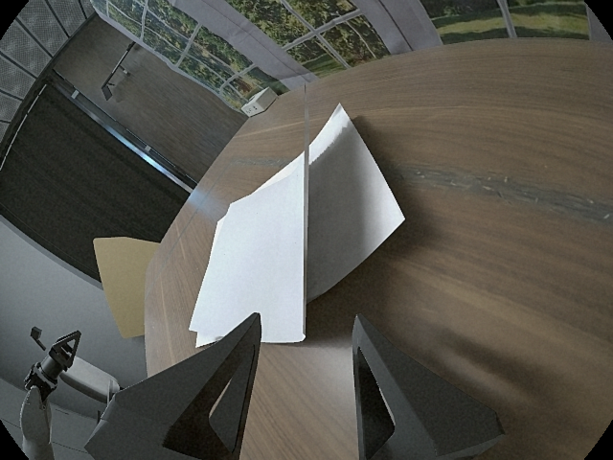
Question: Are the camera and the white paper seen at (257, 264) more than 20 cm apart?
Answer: Yep.

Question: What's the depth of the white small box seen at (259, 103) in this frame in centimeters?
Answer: Approximately 66.8 cm.

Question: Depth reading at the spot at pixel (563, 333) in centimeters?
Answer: Approximately 6.9 cm.

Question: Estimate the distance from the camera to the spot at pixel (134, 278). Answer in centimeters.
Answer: Approximately 154.2 cm.

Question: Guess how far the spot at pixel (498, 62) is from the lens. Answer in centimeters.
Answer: Approximately 17.8 cm.

